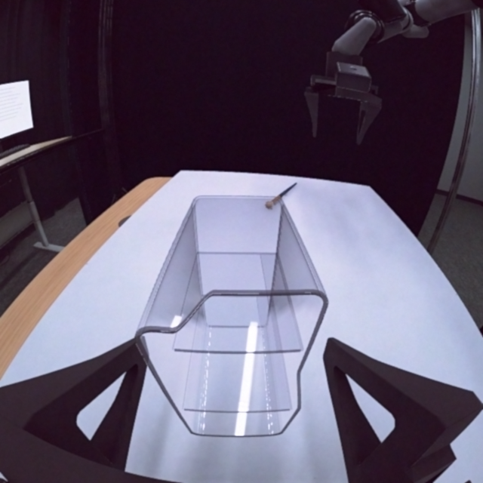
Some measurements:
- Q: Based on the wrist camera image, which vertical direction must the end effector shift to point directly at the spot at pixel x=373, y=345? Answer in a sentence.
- The gripper, to aim squarely at the spot at pixel x=373, y=345, must move in the image down.
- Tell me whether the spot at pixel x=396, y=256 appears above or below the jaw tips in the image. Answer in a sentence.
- In the image, the spot at pixel x=396, y=256 is above the jaw tips.
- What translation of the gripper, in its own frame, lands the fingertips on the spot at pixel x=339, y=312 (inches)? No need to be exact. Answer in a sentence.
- Using the gripper's own axes, the move from the fingertips to the spot at pixel x=339, y=312 is 4 inches right, 2 inches down and 4 inches forward.
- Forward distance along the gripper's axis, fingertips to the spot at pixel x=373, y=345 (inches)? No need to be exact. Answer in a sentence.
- The approach-axis offset between the TCP and the spot at pixel x=373, y=345 is 2 inches.
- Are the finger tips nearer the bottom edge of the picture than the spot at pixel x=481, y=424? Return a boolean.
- False.
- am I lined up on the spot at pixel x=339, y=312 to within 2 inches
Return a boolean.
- false
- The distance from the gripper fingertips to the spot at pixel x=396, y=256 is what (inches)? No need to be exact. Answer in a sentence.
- Distance from the claw tips to the spot at pixel x=396, y=256 is estimated at 12 inches.
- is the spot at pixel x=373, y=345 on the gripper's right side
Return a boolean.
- true
